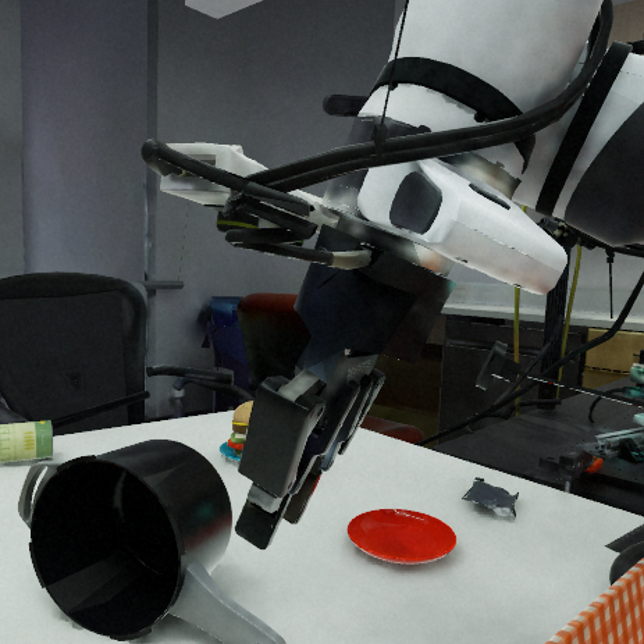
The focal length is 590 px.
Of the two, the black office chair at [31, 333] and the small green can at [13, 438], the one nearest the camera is the small green can.
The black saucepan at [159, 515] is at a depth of 17 inches.
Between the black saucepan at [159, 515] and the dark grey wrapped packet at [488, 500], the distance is 13 inches.
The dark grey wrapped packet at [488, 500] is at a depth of 23 inches.
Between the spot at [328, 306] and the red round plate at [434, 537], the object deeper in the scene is the red round plate at [434, 537].
